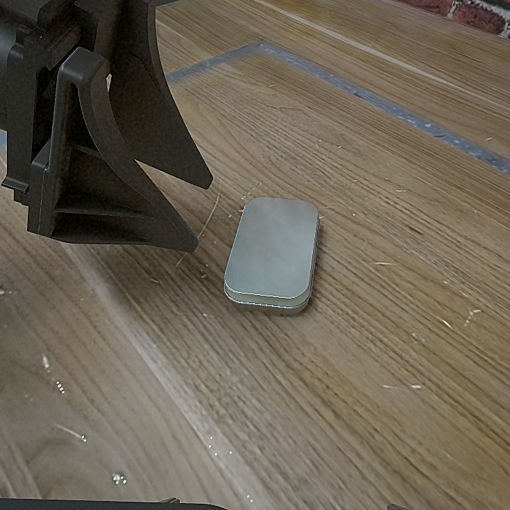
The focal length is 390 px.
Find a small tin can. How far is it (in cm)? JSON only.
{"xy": [272, 279], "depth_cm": 26.7}
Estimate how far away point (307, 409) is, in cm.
23.5
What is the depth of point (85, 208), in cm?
19.9
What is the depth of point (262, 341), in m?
0.262
